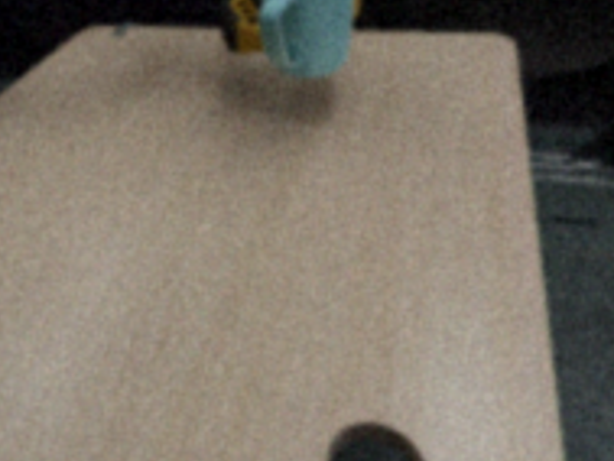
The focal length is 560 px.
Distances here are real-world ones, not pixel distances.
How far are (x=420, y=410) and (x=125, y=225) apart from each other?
261mm

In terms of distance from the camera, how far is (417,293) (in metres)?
0.418

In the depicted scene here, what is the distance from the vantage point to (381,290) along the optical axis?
0.419 metres

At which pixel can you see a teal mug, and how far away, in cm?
(300, 1), 46.4 cm

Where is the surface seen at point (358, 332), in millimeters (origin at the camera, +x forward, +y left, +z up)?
(393, -27, -62)

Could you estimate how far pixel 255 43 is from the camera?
512 mm

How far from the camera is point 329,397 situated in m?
0.360

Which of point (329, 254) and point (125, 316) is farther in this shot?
point (329, 254)

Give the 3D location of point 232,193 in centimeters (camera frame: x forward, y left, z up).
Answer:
(49.5, 7.1, 3.6)

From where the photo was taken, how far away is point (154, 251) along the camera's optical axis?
44.2 cm

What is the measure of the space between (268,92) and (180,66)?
5.59 inches

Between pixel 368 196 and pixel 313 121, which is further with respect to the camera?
pixel 313 121

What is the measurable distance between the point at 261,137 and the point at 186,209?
12.4 centimetres

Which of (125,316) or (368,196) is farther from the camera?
(368,196)

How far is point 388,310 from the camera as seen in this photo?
40.7 centimetres

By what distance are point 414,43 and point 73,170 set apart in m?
0.437

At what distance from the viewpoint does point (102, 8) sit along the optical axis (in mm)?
1797

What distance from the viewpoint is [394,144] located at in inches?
21.48
